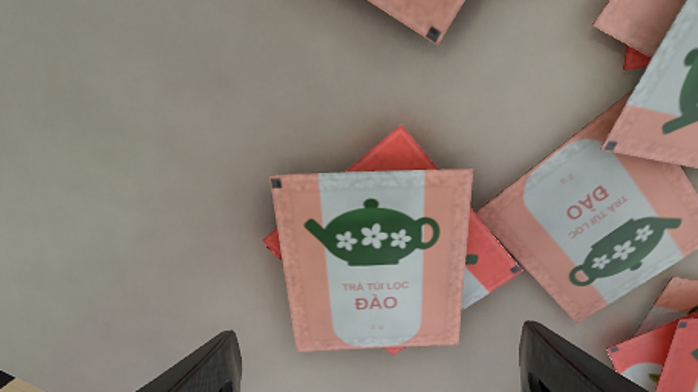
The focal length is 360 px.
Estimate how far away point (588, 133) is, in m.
0.122
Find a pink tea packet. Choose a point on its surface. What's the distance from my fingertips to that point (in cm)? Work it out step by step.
Where the fingertips would meet: at (377, 348), depth ≈ 9.5 cm
Pink tea packet: at (384, 235), depth ≈ 12.1 cm
Forward = object depth − fingertip depth = 12.1 − 9.5 = 2.6 cm
Right of the fingertips ≈ 0.2 cm
Down from the fingertips ≈ -2.7 cm
Distance = √(forward² + right² + down²) = √(2.6² + 0.2² + (-2.7)²) = 3.8 cm
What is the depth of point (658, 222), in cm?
13.5
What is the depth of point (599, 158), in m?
0.125
